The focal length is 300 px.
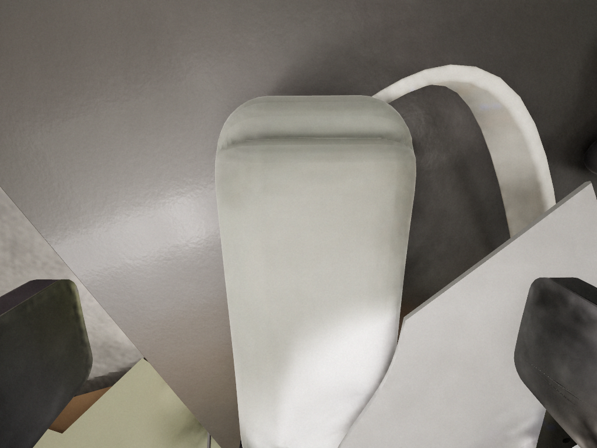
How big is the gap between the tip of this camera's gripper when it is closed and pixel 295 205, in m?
0.029

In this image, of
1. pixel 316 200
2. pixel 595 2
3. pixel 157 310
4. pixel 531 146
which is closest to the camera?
pixel 316 200

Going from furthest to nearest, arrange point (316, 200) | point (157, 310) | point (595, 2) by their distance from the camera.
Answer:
point (157, 310) > point (595, 2) > point (316, 200)

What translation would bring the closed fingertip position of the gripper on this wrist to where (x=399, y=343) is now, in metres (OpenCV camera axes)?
(0.033, 0.024, 0.031)

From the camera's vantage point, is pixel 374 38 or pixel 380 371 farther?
pixel 374 38

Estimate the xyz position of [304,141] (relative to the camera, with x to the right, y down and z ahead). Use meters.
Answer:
(0.002, -0.025, 0.091)

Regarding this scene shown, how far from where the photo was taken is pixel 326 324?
0.342 ft

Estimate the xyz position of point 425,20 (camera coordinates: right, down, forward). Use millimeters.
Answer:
(58, -93, 139)

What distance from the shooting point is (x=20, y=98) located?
150 millimetres

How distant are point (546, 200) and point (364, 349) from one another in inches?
3.75

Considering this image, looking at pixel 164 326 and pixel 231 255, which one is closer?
pixel 231 255

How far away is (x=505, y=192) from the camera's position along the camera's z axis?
0.457 feet

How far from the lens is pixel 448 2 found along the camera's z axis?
136 mm

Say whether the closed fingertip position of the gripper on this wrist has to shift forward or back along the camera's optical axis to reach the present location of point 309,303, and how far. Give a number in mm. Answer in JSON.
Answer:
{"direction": "forward", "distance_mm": 30}

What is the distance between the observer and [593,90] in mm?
150

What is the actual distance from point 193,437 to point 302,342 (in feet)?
3.099

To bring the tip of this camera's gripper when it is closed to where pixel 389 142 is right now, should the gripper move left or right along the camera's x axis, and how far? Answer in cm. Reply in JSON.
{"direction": "right", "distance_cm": 2.6}

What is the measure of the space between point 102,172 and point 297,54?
11.9 cm

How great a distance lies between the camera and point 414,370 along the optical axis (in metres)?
0.104

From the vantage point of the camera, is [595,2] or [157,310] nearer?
[595,2]

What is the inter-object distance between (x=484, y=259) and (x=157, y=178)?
0.510 ft

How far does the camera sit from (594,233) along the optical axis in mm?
90

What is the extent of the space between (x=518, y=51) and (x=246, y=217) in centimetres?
15.2

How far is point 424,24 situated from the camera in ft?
0.457

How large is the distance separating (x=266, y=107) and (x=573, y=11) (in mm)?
153

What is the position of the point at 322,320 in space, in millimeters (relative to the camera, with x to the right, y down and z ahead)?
(8, 33, 104)

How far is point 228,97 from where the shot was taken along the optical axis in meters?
0.150
